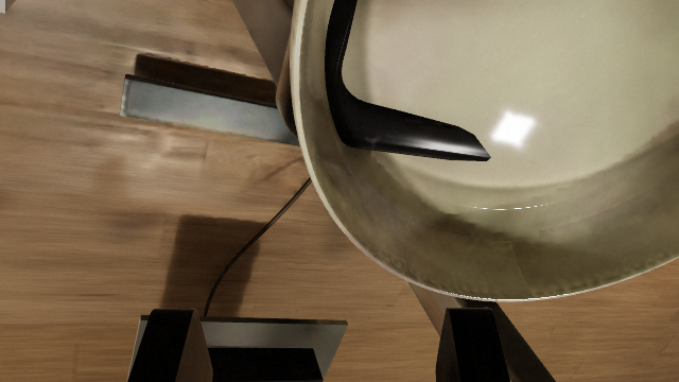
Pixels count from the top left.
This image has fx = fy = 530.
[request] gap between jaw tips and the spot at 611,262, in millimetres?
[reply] 271 millimetres.
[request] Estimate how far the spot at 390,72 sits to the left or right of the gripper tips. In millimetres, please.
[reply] Right: 27 millimetres.
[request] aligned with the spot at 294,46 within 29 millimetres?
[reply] Yes.
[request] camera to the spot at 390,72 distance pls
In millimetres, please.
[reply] 248 millimetres.
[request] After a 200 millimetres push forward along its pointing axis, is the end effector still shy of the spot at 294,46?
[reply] No.
